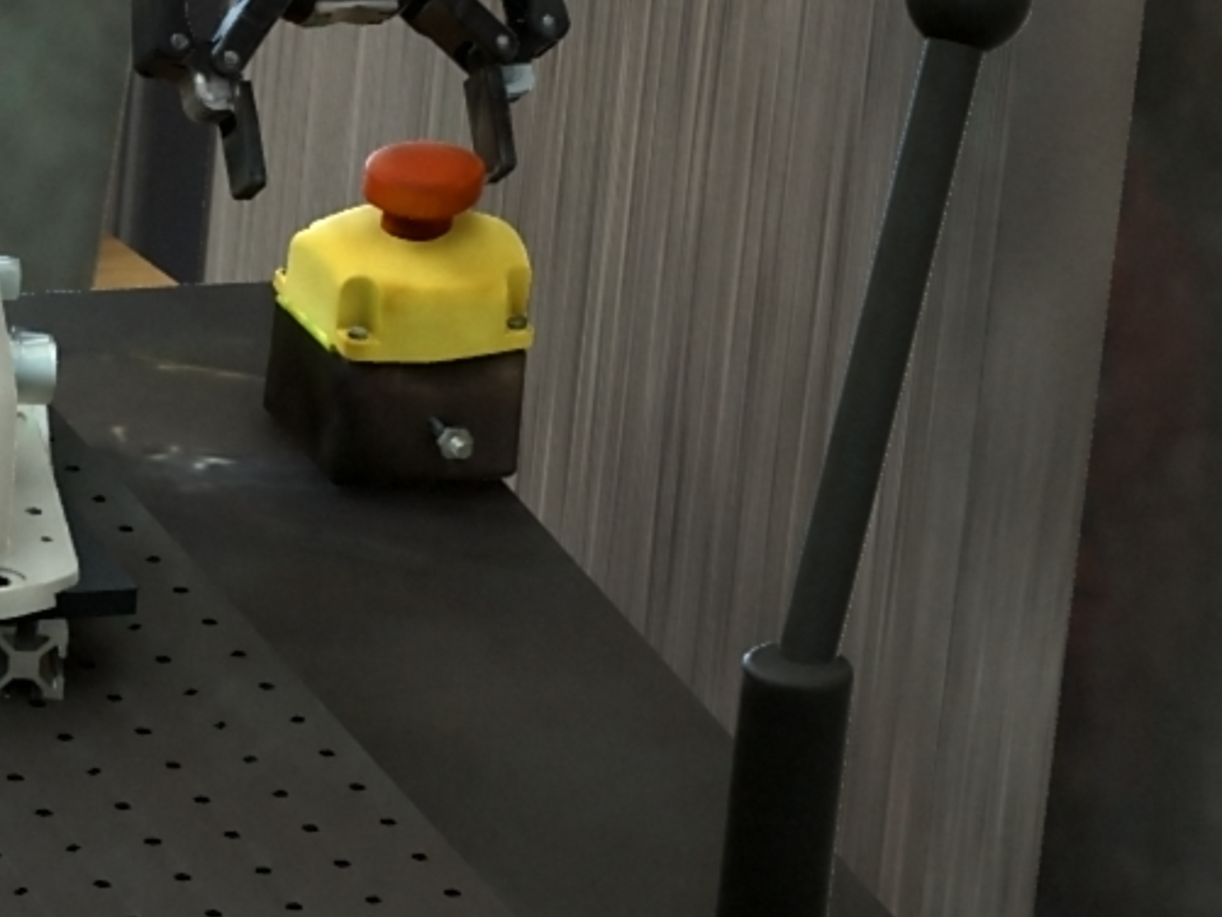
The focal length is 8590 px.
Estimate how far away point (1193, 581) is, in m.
3.290
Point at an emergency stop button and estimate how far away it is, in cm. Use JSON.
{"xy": [418, 401], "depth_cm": 287.8}
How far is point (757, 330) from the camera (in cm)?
322.4
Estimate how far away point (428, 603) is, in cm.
279.7
